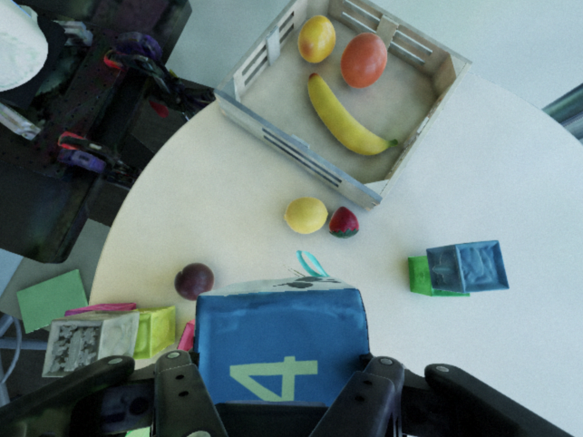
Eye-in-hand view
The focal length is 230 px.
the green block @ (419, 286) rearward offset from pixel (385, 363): 25.0 cm.
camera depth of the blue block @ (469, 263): 25.8 cm.
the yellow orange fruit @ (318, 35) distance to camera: 37.8 cm.
